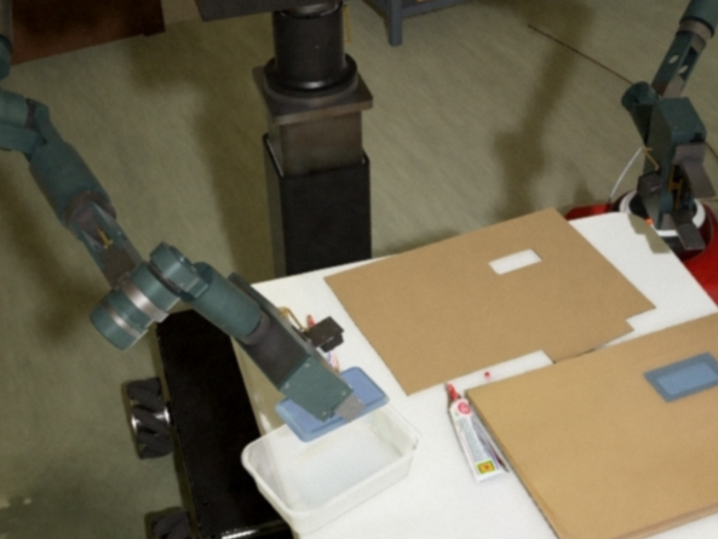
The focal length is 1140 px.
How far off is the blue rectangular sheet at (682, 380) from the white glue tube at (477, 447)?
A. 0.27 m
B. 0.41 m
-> A.
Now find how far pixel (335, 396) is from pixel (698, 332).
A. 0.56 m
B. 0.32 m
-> A.
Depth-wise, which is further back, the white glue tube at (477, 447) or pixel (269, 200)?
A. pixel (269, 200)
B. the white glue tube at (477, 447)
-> A.
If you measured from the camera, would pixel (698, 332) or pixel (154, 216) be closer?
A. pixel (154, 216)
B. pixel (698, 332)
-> B.
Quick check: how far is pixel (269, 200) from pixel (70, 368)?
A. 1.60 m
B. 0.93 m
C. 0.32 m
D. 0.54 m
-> B.
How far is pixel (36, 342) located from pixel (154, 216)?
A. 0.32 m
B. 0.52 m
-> B.
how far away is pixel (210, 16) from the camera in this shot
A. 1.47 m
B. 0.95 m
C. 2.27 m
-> A.
